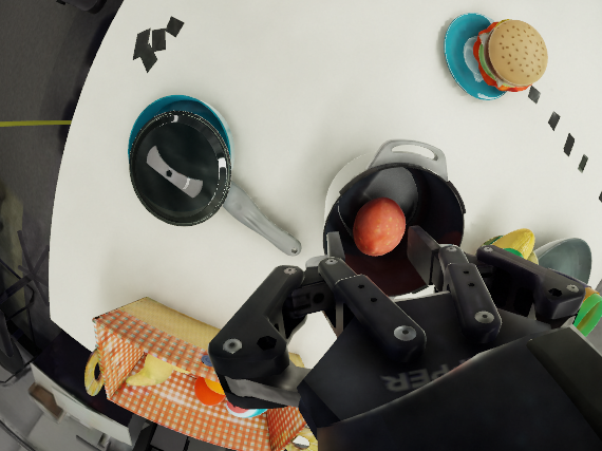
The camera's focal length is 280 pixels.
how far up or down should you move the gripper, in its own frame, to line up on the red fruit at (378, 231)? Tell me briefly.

It's 19 mm down in the gripper's frame.

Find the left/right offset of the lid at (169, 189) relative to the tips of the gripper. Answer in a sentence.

The left/right gap between the gripper fingers and the lid at (169, 189) measures 170 mm to the left.

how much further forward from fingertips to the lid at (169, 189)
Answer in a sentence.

The forward distance from the fingertips along the gripper's axis to the lid at (169, 189) is 84 mm.

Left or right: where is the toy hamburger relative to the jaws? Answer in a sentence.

For alignment with the toy hamburger, the direction of travel is right.

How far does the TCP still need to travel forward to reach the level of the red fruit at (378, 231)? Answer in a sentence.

The fingertips would come level with the red fruit at (378, 231) after a forward move of 66 mm.

